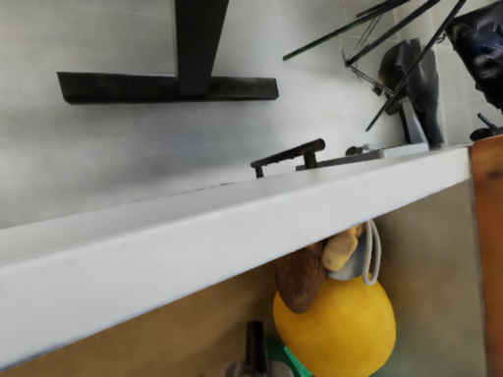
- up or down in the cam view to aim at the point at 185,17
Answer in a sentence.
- In the camera picture, the jaws need to travel toward the point at 185,17 by going up.
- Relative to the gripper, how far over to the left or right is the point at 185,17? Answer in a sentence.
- The left-right offset of the point at 185,17 with respect to the end effector is 113 millimeters to the left.
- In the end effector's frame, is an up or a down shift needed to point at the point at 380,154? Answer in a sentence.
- In the tool frame, the vertical direction toward the point at 380,154 is up.
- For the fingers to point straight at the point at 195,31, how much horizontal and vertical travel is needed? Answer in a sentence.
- Centering the claw on the point at 195,31 means moving it 107 millimeters to the left and 395 millimeters up.
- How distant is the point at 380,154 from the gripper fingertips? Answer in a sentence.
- The distance separating the point at 380,154 from the fingertips is 223 millimeters.
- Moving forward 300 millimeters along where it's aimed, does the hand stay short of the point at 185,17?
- No.
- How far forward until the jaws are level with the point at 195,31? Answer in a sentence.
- For the fingertips to be even with the point at 195,31, the arm must advance 183 millimeters.
